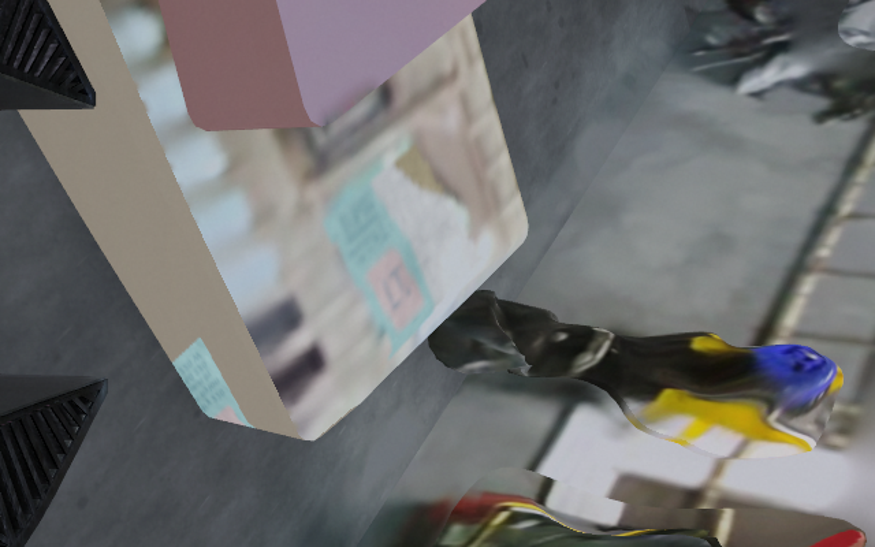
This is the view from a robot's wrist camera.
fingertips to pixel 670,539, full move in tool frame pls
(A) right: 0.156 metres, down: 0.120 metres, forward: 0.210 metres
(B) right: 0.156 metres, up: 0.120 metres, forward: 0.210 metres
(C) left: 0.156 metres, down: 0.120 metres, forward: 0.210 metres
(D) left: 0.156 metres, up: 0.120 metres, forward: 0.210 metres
A
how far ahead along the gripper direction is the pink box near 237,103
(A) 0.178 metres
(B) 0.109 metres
A
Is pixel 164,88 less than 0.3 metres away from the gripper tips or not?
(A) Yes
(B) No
A
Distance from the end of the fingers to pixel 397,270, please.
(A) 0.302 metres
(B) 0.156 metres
A
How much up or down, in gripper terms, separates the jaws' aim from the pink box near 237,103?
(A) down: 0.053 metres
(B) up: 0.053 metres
B
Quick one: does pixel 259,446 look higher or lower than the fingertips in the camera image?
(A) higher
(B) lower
B
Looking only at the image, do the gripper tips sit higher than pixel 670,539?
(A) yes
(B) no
A
